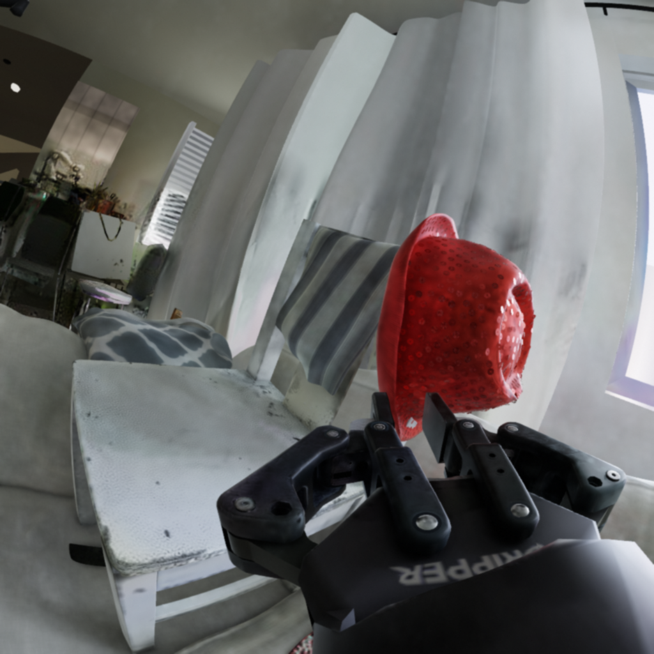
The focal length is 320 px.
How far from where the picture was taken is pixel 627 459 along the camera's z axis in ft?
1.318

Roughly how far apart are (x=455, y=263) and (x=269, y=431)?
0.266 meters

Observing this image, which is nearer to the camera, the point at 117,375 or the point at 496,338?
the point at 496,338

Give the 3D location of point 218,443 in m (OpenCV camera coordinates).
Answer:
(-0.106, 0.114, 0.289)

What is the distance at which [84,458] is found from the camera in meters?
0.184

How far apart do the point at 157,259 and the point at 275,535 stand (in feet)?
6.106

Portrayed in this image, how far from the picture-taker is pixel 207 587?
311mm

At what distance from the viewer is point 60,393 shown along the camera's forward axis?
1.334 ft

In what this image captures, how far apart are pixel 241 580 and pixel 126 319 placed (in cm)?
50.1

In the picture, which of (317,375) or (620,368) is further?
(620,368)

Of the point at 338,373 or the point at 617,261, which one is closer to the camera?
the point at 338,373

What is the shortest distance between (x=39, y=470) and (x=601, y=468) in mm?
616

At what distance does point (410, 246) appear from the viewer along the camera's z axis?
194 millimetres

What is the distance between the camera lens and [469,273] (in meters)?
0.203

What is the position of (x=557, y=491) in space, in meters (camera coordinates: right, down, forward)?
(0.091, 0.065, 0.092)

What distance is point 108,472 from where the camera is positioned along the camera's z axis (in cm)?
18.6

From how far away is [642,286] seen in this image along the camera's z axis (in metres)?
0.498
